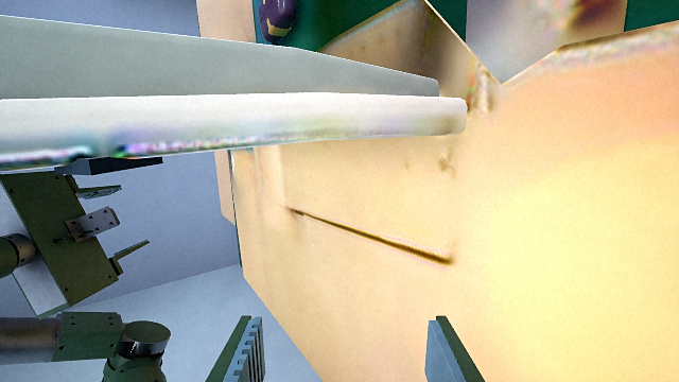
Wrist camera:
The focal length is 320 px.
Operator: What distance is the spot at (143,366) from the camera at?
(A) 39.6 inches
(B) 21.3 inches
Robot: B
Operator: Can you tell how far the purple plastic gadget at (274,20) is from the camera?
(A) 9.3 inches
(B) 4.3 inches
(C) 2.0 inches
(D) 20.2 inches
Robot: D
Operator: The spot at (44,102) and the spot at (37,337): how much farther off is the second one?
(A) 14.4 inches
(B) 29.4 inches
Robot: A
